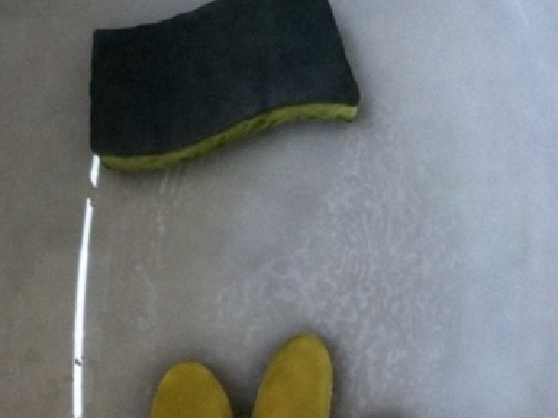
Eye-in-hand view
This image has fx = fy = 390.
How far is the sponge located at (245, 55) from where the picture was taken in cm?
15.8

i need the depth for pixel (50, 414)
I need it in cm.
13.7

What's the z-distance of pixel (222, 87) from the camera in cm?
15.4

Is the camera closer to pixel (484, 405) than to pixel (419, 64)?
Yes.

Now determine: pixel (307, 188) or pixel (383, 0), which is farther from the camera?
pixel (383, 0)

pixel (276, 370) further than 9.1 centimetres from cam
Yes.

